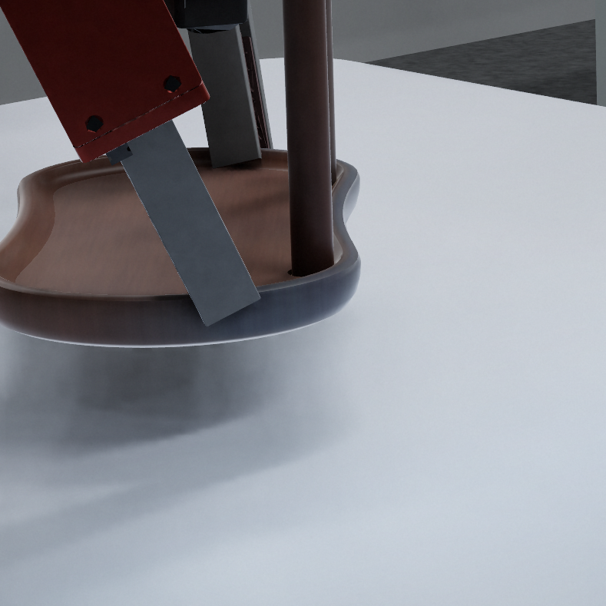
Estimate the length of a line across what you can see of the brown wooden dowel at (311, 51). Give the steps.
Physical size ~ 1.5 cm
Endpoints: (284, 52), (327, 51)
Size in pixels = sqrt((327 - 284)**2 + (52 - 51)**2) = 43 px
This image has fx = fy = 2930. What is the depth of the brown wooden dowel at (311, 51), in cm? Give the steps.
Depth = focal length * physical size / size in pixels = 2930 * 1.5 / 43 = 102.2 cm
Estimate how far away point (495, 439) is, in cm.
100.5
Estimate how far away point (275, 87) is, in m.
1.64
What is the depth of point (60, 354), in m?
1.13
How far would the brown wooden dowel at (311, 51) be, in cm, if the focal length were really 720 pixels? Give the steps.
Depth = focal length * physical size / size in pixels = 720 * 1.5 / 43 = 25.1 cm
